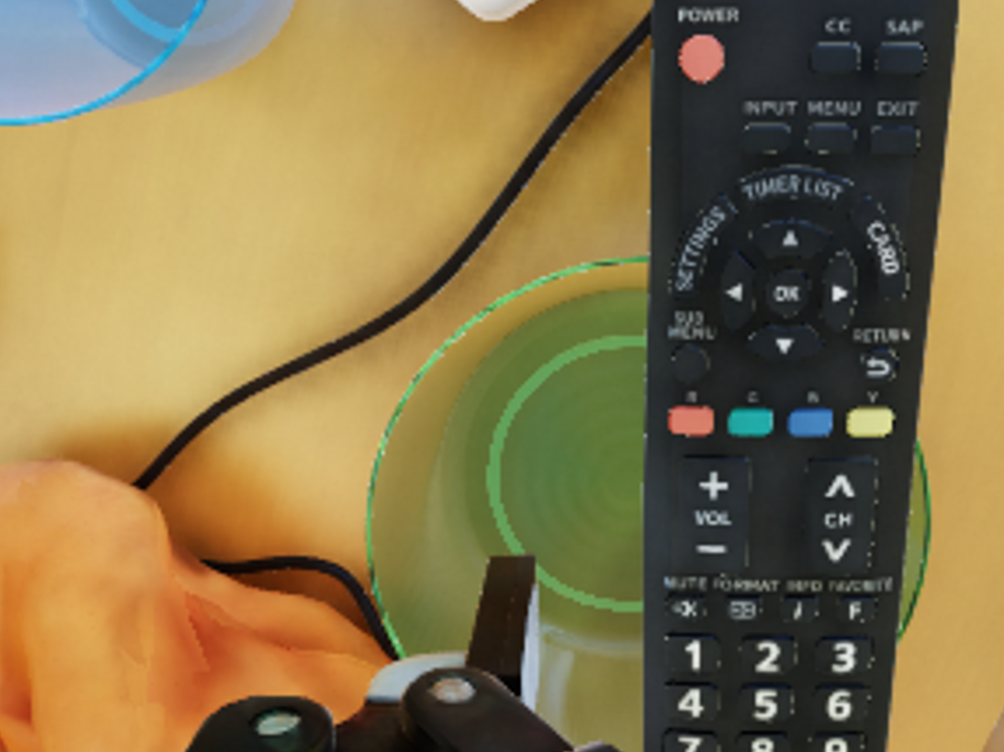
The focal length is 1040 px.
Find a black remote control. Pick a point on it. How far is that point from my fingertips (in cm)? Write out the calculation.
Where the fingertips would meet: at (763, 588), depth ~ 16.9 cm
Black remote control: at (760, 138), depth ~ 17.2 cm
Ahead = object depth - fingertip depth = 17.2 - 16.9 = 0.3 cm
Right of the fingertips ~ 0.0 cm
Down from the fingertips ~ -7.4 cm
Total distance = sqrt(ahead**2 + right**2 + down**2) = sqrt(0.3**2 + 0.0**2 + (-7.4)**2) = 7.4 cm
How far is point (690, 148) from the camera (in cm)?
17.4
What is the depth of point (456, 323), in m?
0.25
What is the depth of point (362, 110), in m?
0.24
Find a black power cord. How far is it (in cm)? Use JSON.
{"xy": [390, 316], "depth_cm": 23.8}
